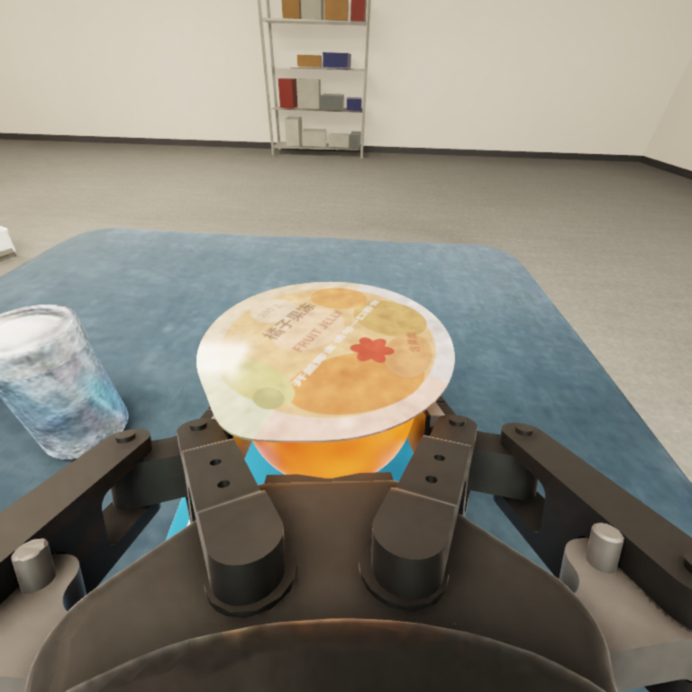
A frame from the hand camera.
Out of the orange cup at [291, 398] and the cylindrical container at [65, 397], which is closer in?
The orange cup.

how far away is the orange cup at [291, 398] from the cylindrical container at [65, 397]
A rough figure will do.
About 8 in.

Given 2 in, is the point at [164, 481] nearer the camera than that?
No.

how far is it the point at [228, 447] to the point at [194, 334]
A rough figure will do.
About 12 in.

